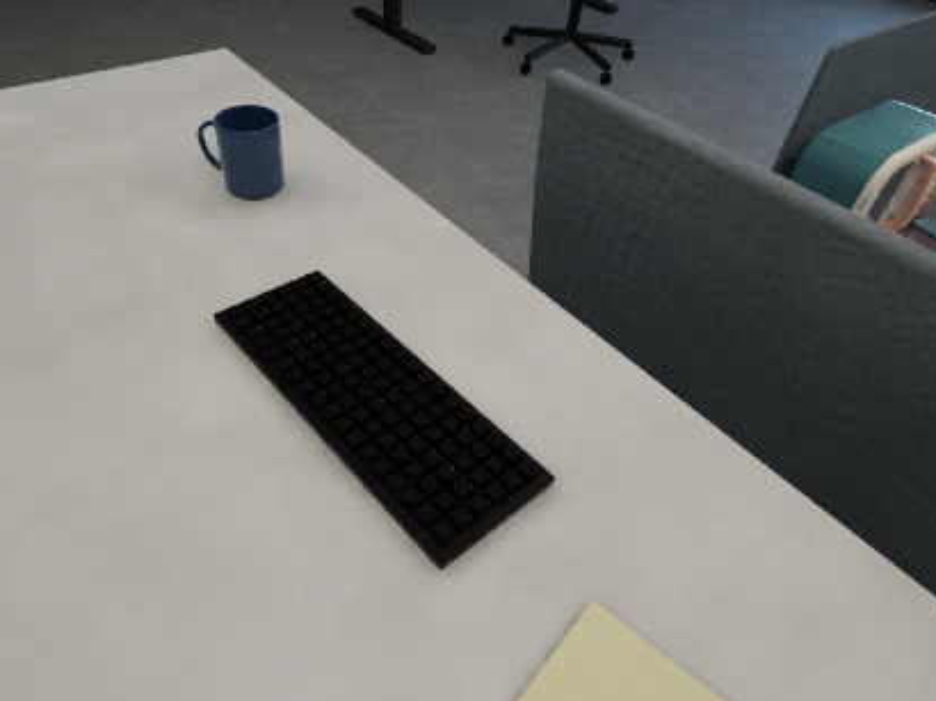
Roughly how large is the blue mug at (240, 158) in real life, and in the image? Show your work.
Physical size ≈ 12.1 cm
Opposite edges: (235, 105), (245, 200)
Size in pixels = √((245 - 235)² + (200 - 105)²) = 96 px
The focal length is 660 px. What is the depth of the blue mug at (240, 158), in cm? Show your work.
Distance from the camera = focal length · physical size / size in pixels = 660 · 12.1 / 96 = 83.2 cm
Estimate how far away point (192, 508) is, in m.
0.534
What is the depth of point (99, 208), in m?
0.831
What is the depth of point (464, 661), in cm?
45.9
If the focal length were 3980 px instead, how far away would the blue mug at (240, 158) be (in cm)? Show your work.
Distance from the camera = focal length · physical size / size in pixels = 3980 · 12.1 / 96 = 501.6 cm
